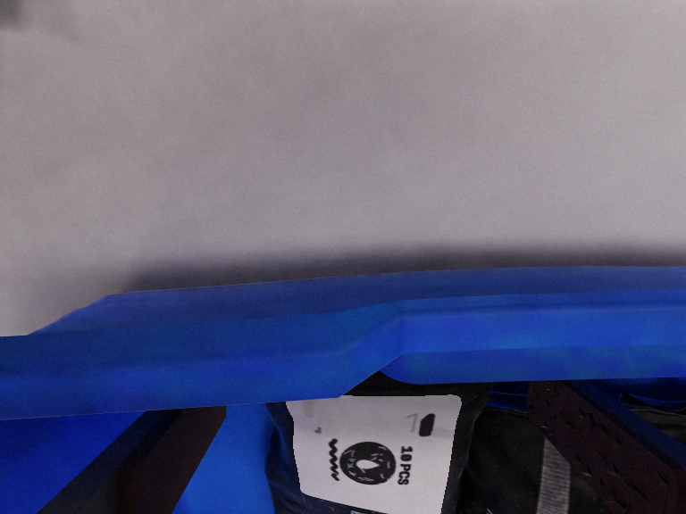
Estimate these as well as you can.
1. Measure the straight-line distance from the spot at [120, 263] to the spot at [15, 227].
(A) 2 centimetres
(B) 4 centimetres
B
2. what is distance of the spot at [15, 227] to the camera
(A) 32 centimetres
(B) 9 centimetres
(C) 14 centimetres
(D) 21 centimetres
C
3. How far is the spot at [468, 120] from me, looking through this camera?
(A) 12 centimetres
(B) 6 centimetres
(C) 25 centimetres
A
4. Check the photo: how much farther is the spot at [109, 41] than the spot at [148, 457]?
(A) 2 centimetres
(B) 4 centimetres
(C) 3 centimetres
B
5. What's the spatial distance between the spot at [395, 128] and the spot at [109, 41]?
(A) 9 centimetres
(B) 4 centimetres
A
